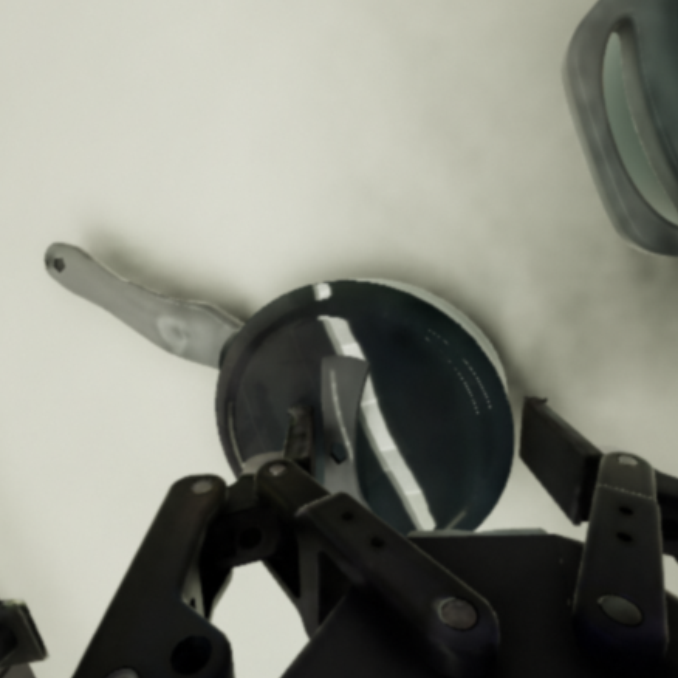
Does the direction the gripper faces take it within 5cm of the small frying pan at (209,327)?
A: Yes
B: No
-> B
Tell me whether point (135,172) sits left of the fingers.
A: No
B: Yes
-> B
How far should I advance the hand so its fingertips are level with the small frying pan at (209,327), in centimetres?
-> 1.9cm
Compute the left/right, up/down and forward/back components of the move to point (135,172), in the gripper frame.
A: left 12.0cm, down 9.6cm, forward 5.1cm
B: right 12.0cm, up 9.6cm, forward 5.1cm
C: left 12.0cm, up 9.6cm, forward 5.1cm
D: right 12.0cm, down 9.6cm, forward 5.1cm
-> C
